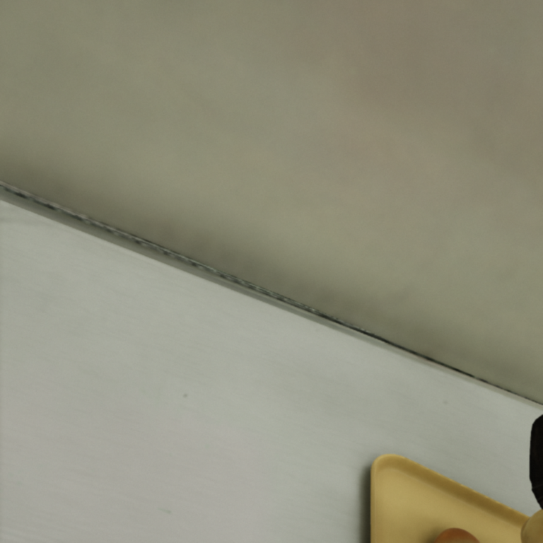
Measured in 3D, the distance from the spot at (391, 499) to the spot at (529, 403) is 351 millimeters.
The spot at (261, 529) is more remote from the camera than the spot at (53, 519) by 57 millimeters.
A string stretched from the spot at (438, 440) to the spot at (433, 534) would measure 122 millimeters.
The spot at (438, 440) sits 572 millimeters from the camera.
